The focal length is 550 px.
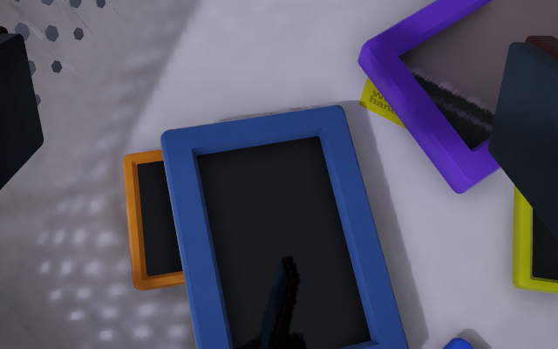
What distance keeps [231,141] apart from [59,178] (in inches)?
2.81

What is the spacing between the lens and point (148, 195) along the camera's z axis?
0.689 ft

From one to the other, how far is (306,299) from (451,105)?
95 mm

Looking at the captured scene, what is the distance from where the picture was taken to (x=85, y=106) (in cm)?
21.8

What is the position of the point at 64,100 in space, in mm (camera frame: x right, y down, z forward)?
(-81, -28, 209)

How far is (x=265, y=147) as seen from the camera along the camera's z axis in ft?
0.677

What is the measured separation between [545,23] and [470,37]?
33 millimetres

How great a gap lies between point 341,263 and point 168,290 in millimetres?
66

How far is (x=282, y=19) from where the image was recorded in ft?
0.781

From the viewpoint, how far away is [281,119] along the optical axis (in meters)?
0.206

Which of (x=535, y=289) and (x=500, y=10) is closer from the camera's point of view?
(x=535, y=289)

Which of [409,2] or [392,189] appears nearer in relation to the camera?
[392,189]

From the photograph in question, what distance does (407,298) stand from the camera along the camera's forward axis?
20.7cm

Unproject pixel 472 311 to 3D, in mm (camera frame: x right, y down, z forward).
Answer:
(72, 51, 206)

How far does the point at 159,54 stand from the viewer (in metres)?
0.233

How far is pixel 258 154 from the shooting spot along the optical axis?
0.673 feet
